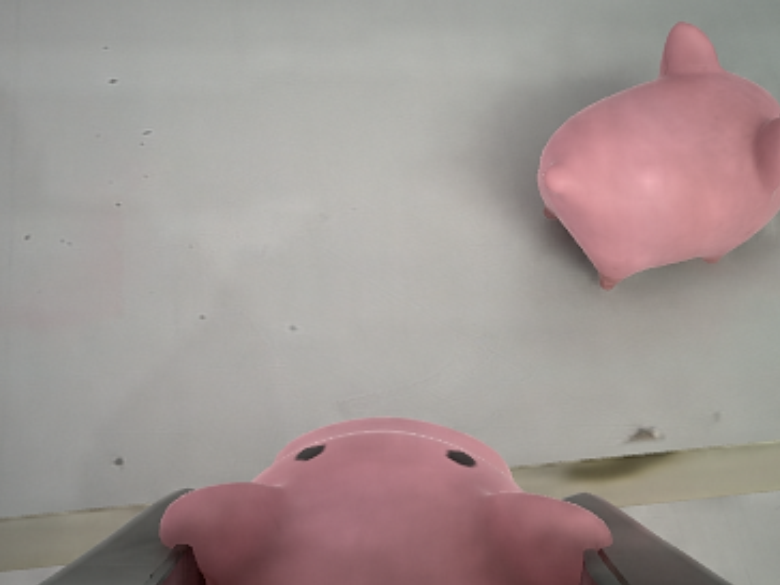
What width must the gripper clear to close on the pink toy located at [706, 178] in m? Approx. 0.040 meters
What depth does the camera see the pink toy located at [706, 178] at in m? Approx. 0.203 meters
